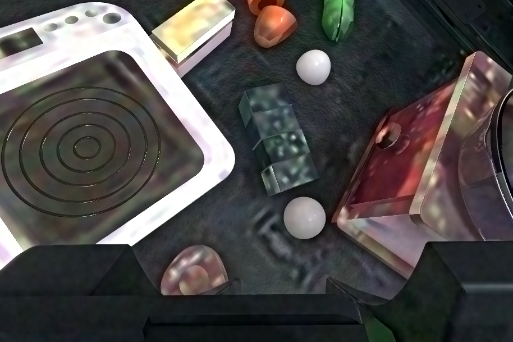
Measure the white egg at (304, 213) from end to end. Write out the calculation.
True span ~ 3.5 cm
Opposite edges: (304, 197), (304, 239)
Span in the image = 239 - 197 = 42 px
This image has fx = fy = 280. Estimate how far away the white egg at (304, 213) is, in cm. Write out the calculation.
Distance = focal length * true span / span in the image = 280 * 3.5 / 42 = 23.3 cm
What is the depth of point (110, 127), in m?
0.19
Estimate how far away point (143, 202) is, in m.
0.18
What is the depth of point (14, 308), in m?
0.04
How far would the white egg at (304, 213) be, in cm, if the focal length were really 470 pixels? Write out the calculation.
Distance = focal length * true span / span in the image = 470 * 3.5 / 42 = 39.2 cm
